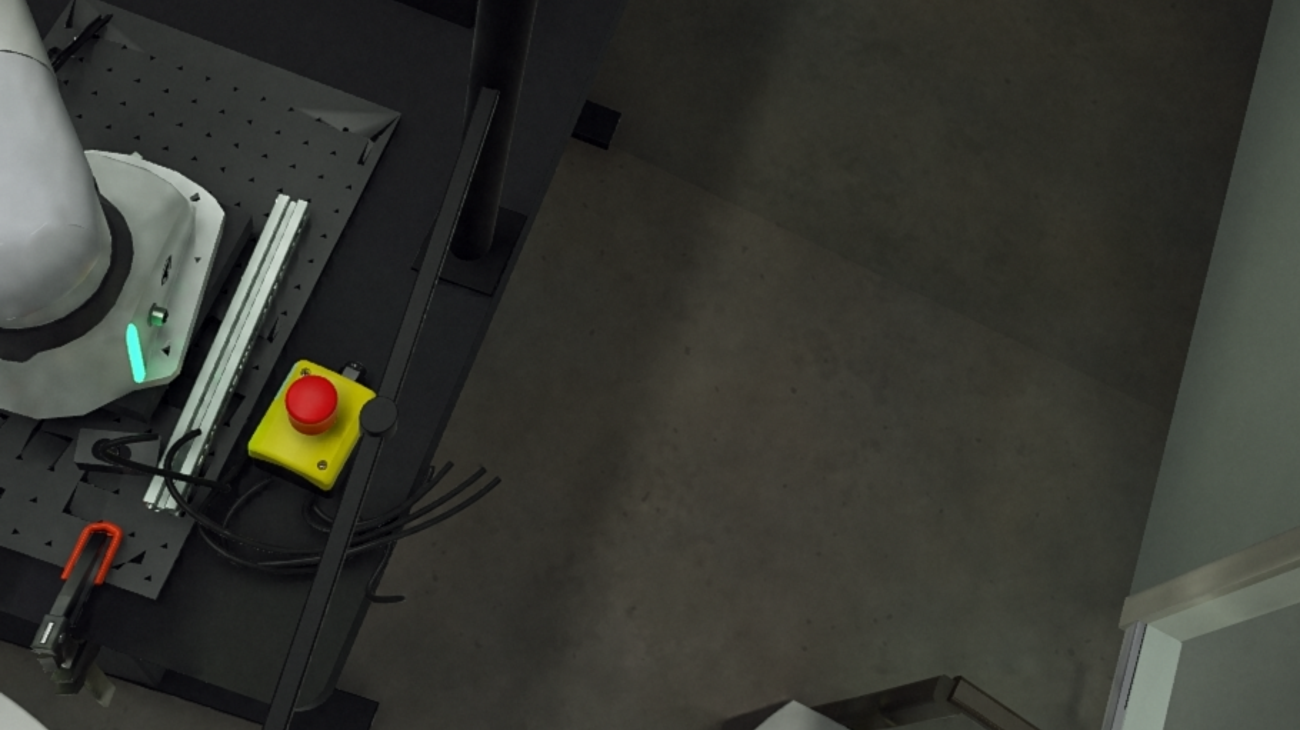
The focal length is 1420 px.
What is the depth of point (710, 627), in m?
1.977
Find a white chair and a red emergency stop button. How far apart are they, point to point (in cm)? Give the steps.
White chair: at (882, 703), depth: about 157.8 cm
Red emergency stop button: at (317, 406), depth: about 105.1 cm
Gap across the image: about 62.7 cm
Depth gap = 157.8 - 105.1 = 52.7 cm
Distance = sqrt(gap across the image^2 + depth gap^2) = sqrt(62.7^2 + 52.7^2) = 81.9 cm
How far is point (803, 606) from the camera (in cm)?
202.3
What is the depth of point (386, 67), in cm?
130.3
